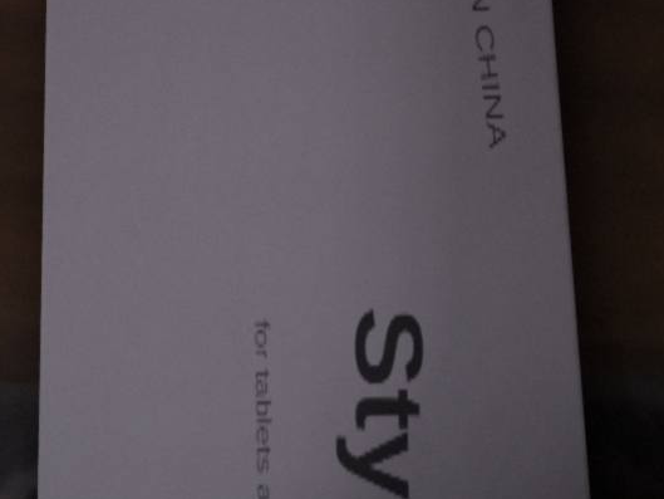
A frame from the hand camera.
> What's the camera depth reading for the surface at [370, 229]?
Roughly 11 centimetres from the viewpoint.
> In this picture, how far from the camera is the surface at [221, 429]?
About 10 centimetres.
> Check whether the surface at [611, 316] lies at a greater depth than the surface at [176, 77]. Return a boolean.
true
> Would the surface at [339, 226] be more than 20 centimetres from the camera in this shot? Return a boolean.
false
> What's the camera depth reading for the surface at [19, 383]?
I'd say 13 centimetres.
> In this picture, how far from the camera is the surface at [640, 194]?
14 centimetres.
